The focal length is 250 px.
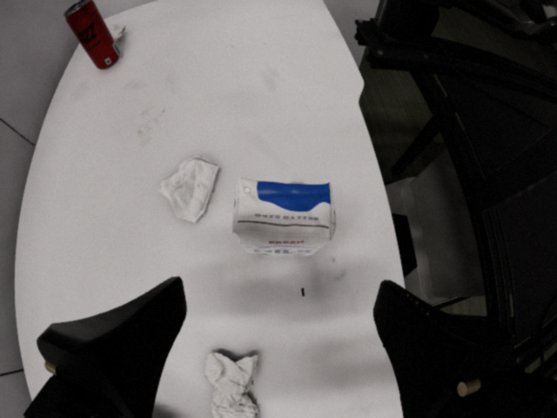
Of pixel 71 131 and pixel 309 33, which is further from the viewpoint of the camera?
pixel 309 33

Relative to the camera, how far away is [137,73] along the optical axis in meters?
0.340

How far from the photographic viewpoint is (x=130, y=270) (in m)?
0.251

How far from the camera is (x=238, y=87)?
32.6 centimetres

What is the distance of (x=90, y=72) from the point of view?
1.146 ft

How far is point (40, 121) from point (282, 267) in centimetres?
51.9

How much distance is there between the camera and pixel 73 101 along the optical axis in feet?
1.077

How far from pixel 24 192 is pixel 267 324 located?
455 millimetres

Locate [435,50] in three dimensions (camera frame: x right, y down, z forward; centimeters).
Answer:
(33.7, -33.8, 39.0)

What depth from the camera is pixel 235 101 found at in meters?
0.318

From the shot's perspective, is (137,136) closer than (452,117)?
Yes

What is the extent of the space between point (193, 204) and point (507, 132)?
1.854 ft

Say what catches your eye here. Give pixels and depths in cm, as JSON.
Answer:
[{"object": "crumpled white paper", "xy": [231, 401], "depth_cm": 19.8}, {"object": "red drink can", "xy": [99, 39], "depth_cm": 28.3}]

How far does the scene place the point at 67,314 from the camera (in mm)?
229

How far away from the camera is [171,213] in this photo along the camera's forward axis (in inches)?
10.69

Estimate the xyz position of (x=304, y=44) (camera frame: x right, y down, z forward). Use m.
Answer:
(0.043, -0.274, 0.358)

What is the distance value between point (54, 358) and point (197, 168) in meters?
0.246

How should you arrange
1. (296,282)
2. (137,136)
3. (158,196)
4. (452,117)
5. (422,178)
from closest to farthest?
(296,282), (158,196), (137,136), (452,117), (422,178)
